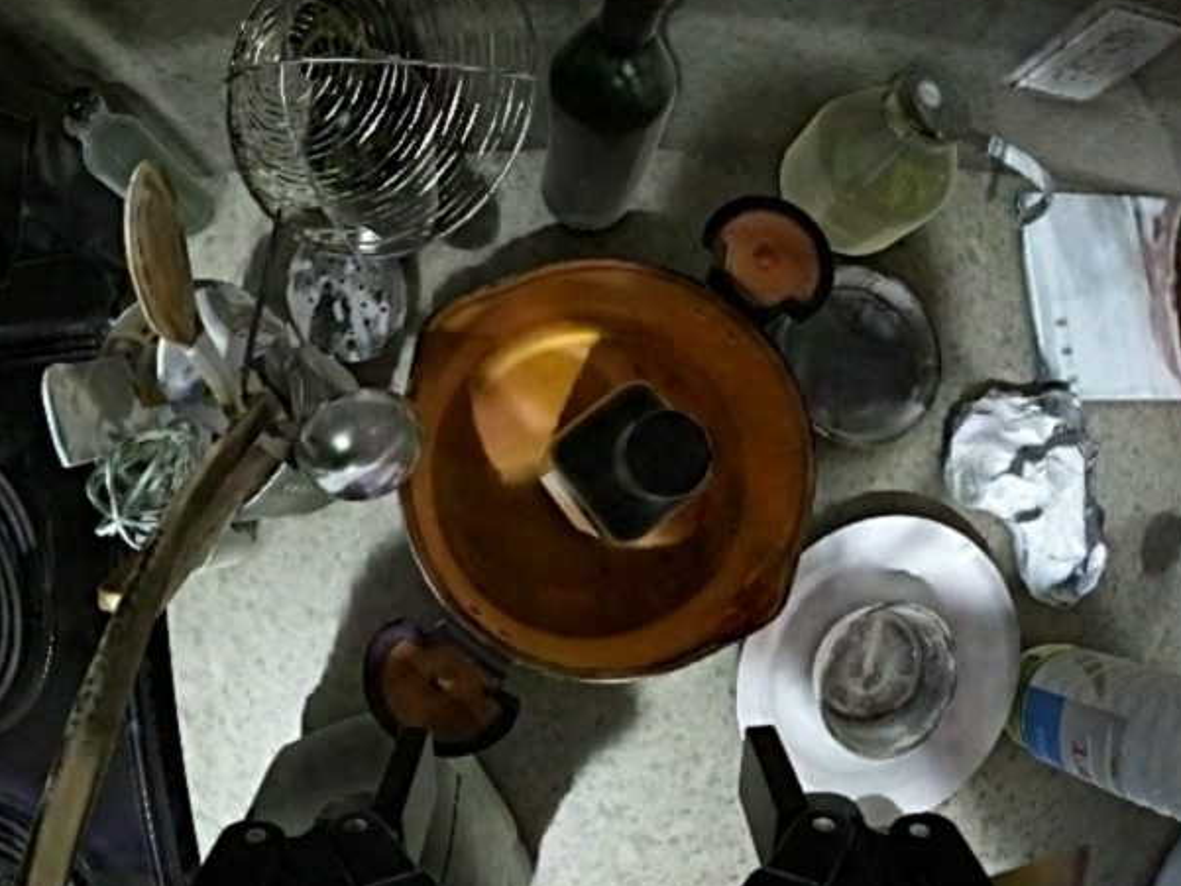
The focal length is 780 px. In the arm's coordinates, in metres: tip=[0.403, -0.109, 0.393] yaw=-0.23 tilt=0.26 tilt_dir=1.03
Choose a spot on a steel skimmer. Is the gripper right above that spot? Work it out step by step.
Steel skimmer: pixel (319, 329)
Going straight down, the gripper lands at: (540, 589)
Offset right in the picture ≈ -0.107 m
Offset up in the picture ≈ 0.137 m
Picture right, in the arm's axes = (cos(yaw), sin(yaw)) = (cos(-0.23), sin(-0.23)) = (0.974, -0.228)
Picture up, in the arm's axes = (-sin(yaw), cos(yaw)) = (0.228, 0.974)
Move = offset right × picture right + offset up × picture up = -0.107 × (0.974, -0.228) + 0.137 × (0.228, 0.974) = (-0.073, 0.158) m
Goal = tip + move = (0.403, -0.109) + (-0.073, 0.158) = (0.330, 0.049) m
Length of the move = √((-0.073)² + 0.158²) = 0.174 m
Lined up (within 0.02 m)? 0.174 ≥ 0.02, so no
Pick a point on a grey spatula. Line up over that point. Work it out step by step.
Grey spatula: pixel (111, 389)
Going straight down, the gripper lands at: (540, 589)
Offset right in the picture ≈ -0.223 m
Offset up in the picture ≈ 0.113 m
Picture right, in the arm's axes = (cos(yaw), sin(yaw)) = (cos(-0.23), sin(-0.23)) = (0.974, -0.228)
Picture up, in the arm's axes = (-sin(yaw), cos(yaw)) = (0.228, 0.974)
Move = offset right × picture right + offset up × picture up = -0.223 × (0.974, -0.228) + 0.113 × (0.228, 0.974) = (-0.191, 0.161) m
Goal = tip + move = (0.403, -0.109) + (-0.191, 0.161) = (0.212, 0.052) m
Length of the move = √((-0.191)² + 0.161²) = 0.250 m
Lined up before moving (within 0.02 m)? 0.250 ≥ 0.02, so no
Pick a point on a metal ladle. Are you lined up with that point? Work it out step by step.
Metal ladle: pixel (350, 446)
Going straight down, the gripper lands at: (540, 589)
Offset right in the picture ≈ -0.087 m
Offset up in the picture ≈ 0.083 m
Picture right, in the arm's axes = (cos(yaw), sin(yaw)) = (cos(-0.23), sin(-0.23)) = (0.974, -0.228)
Picture up, in the arm's axes = (-sin(yaw), cos(yaw)) = (0.228, 0.974)
Move = offset right × picture right + offset up × picture up = -0.087 × (0.974, -0.228) + 0.083 × (0.228, 0.974) = (-0.066, 0.101) m
Goal = tip + move = (0.403, -0.109) + (-0.066, 0.101) = (0.337, -0.008) m
Length of the move = √((-0.066)² + 0.101²) = 0.121 m
Lined up (within 0.02 m)? 0.121 ≥ 0.02, so no
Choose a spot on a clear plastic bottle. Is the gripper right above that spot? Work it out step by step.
Clear plastic bottle: pixel (1121, 714)
Going straight down, the gripper lands at: (540, 589)
Offset right in the picture ≈ 0.370 m
Offset up in the picture ≈ -0.084 m
Picture right, in the arm's axes = (cos(yaw), sin(yaw)) = (cos(-0.23), sin(-0.23)) = (0.974, -0.228)
Picture up, in the arm's axes = (-sin(yaw), cos(yaw)) = (0.228, 0.974)
Move = offset right × picture right + offset up × picture up = 0.370 × (0.974, -0.228) + (-0.084) × (0.228, 0.974) = (0.341, -0.166) m
Goal = tip + move = (0.403, -0.109) + (0.341, -0.166) = (0.744, -0.275) m
Length of the move = √(0.341² + (-0.166)²) = 0.379 m
Lined up (within 0.02 m)? 0.379 ≥ 0.02, so no
